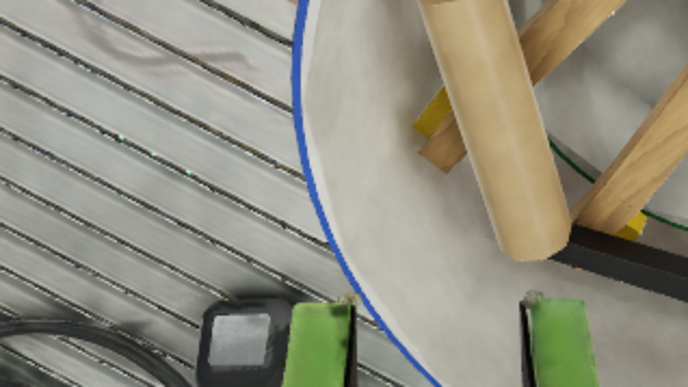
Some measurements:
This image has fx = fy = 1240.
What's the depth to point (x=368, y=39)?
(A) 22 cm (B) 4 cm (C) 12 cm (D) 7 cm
A
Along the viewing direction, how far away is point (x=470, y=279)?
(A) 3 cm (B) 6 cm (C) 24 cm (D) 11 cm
C
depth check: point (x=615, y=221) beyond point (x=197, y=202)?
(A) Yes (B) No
B
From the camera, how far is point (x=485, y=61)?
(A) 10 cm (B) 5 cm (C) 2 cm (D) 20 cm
D
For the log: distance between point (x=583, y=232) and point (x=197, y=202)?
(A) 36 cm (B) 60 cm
A
